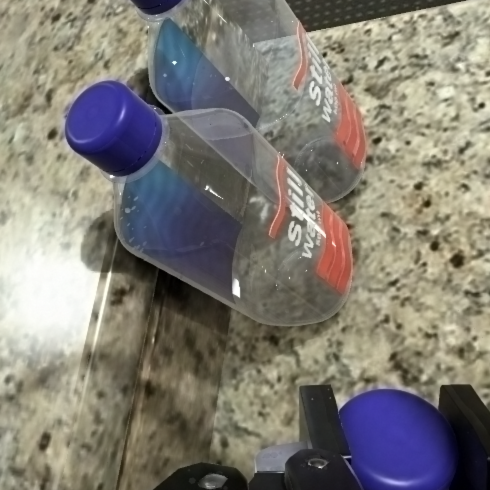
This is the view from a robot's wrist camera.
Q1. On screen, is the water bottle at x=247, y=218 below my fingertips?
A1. no

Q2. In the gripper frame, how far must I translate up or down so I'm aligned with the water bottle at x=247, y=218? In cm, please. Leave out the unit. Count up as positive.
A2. 3.8

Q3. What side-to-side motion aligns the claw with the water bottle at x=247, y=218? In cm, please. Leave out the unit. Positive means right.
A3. -3.4

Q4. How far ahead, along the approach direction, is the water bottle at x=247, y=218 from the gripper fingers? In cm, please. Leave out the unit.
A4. 10.4

